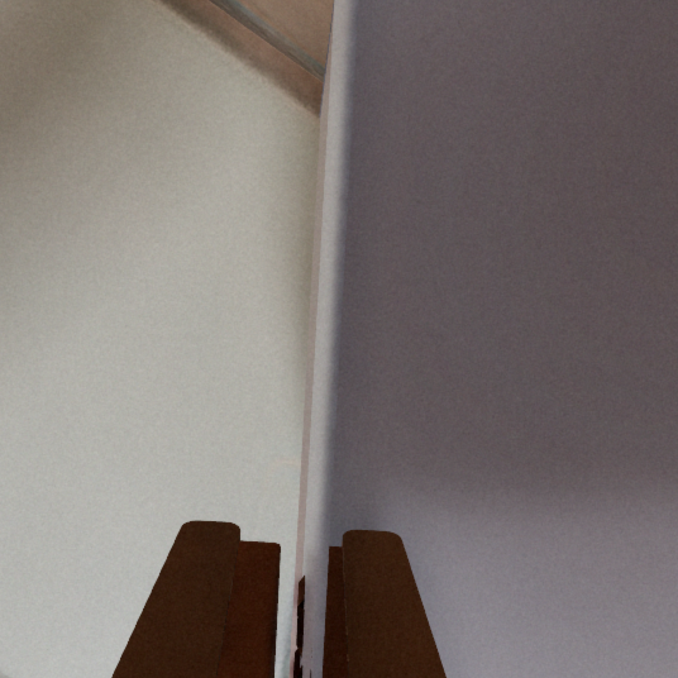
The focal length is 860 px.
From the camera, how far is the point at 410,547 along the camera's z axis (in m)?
0.078

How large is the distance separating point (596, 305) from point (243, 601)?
0.153 ft

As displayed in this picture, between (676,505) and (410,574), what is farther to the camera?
(676,505)

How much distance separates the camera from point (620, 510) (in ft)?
0.264

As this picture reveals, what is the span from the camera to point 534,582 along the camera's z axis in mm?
79

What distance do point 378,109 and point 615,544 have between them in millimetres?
47

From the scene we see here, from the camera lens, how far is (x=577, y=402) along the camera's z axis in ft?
0.267

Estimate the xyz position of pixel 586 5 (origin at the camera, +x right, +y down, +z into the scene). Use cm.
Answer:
(2.4, -3.2, 8.6)

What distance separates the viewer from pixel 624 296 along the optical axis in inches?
3.27

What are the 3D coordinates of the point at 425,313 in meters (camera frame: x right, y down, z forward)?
(0.008, -0.002, 0.081)

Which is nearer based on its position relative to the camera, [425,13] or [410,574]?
[410,574]

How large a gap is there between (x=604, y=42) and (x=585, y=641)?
2.27 inches

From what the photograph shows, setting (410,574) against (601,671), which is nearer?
(410,574)

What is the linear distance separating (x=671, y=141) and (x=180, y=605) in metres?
0.064

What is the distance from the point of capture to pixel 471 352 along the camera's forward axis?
81 mm

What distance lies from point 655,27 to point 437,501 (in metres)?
0.051

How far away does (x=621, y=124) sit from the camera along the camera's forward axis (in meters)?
0.085

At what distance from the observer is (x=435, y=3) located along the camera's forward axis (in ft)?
0.279

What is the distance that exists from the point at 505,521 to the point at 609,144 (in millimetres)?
38

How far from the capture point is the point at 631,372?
0.082 metres

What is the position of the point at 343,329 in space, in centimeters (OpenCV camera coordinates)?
(0.0, -0.1, 8.0)
